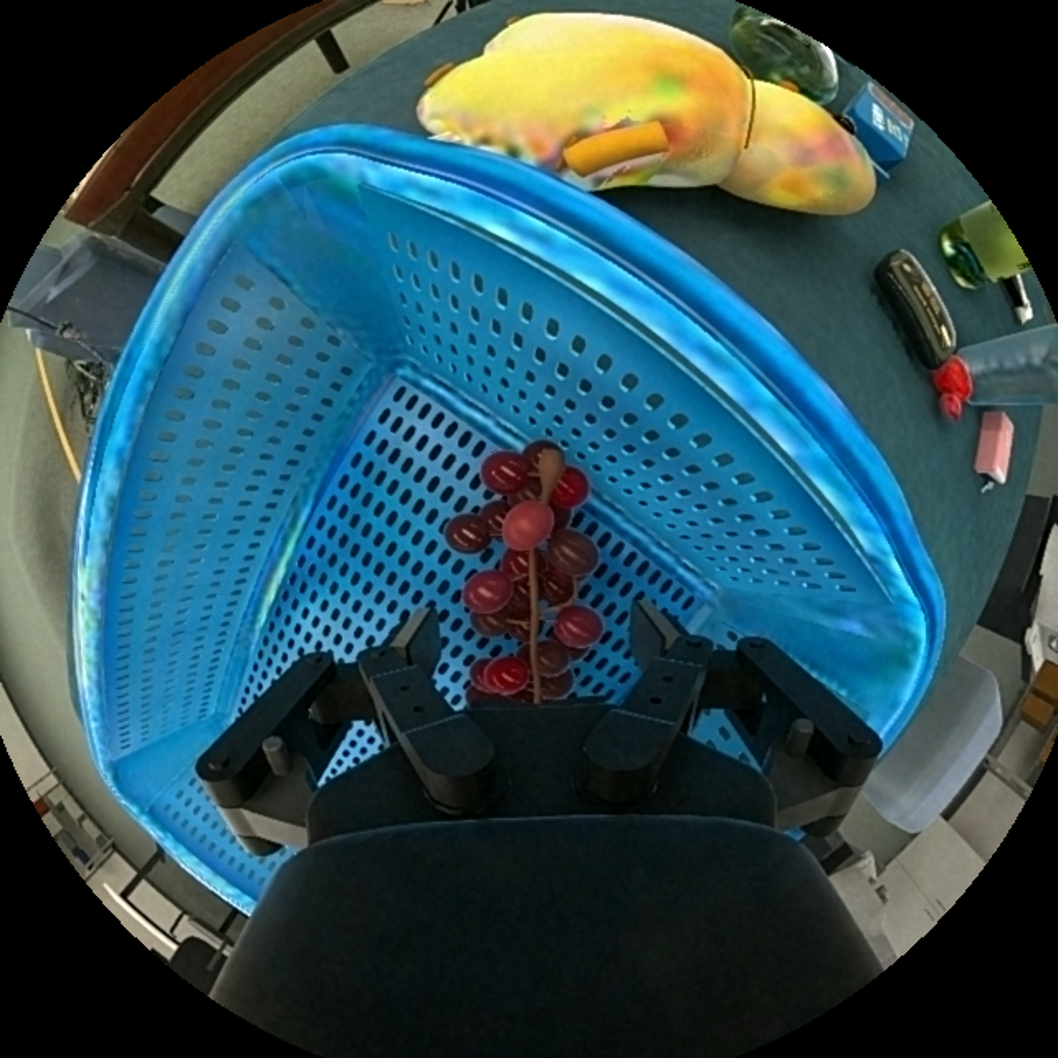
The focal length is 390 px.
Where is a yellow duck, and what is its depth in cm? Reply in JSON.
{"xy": [749, 144], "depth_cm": 8.8}
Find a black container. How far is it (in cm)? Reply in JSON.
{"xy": [913, 316], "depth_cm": 12.6}
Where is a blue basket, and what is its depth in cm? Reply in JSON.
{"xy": [357, 280], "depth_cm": 10.5}
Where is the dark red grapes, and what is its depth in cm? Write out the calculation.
Pixel: (556, 491)
Edges: (466, 581), (598, 563)
Span in pixels = √((598 - 466)² + (581 - 563)²) = 133 px
Real span ≈ 4.9 cm
Distance = focal length × real span / span in pixels = 390 × 4.9 / 133 = 14.4 cm
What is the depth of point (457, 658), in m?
0.178
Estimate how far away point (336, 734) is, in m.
0.091
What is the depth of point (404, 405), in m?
0.161
